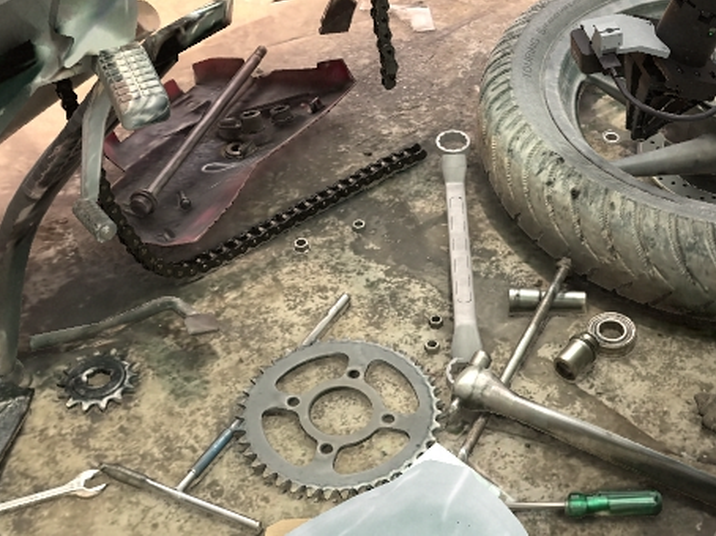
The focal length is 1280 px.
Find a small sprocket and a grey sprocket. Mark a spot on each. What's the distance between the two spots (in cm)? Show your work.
Small sprocket: pixel (96, 366), depth ≈ 125.0 cm
Grey sprocket: pixel (355, 353), depth ≈ 127.1 cm
Gap in the image plane ≈ 25.0 cm
Depth gap = 127.1 - 125.0 = 2.1 cm
Total distance = sqrt(gap in the image plane^2 + depth gap^2) = sqrt(25.0^2 + 2.1^2) = 25.1 cm
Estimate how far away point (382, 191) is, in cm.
149.3
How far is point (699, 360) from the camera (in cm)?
129.8
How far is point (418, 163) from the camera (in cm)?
153.8
